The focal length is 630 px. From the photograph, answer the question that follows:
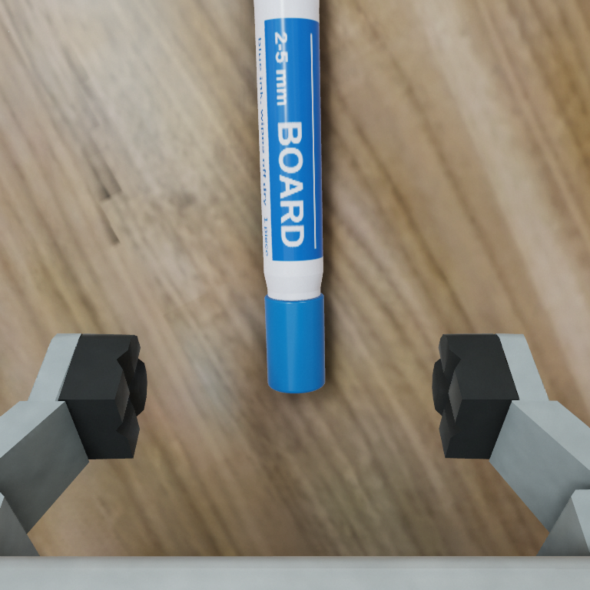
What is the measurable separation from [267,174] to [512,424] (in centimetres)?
9.6

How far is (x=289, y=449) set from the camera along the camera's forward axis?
8.07 inches

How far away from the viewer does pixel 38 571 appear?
0.075 m

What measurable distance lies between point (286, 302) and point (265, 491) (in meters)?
0.071

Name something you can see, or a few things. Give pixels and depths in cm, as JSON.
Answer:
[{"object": "marker", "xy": [289, 246], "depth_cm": 17.3}]

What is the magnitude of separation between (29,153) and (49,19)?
38mm

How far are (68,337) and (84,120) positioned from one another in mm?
93

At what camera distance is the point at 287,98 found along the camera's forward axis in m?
0.165

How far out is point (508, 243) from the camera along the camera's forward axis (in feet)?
0.626

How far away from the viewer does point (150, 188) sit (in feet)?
0.615

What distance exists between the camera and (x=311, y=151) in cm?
17.0

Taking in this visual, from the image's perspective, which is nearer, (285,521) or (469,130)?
(469,130)

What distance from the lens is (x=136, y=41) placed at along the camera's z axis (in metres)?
0.179

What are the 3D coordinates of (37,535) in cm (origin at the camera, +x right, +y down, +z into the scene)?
(-8.7, 8.1, 21.2)

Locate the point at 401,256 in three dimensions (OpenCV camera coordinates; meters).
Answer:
(0.032, -0.012, 0.192)

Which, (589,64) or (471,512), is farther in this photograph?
(471,512)

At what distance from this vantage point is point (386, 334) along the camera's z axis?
19.7 centimetres

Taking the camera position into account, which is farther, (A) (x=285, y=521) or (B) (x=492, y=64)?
(A) (x=285, y=521)
